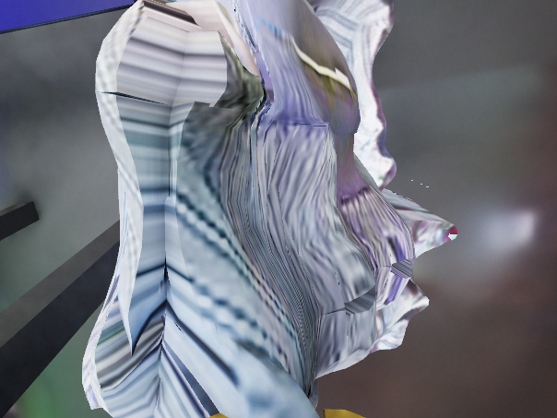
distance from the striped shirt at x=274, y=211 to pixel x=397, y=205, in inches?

17.8 inches or so.

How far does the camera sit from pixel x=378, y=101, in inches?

15.6 inches or so.

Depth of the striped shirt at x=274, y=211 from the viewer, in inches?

Approximately 4.6 inches.

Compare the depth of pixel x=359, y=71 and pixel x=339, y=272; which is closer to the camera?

Pixel x=339, y=272 is nearer the lens.

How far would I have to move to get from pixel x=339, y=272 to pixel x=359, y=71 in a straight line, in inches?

About 12.0 inches, straight-line.

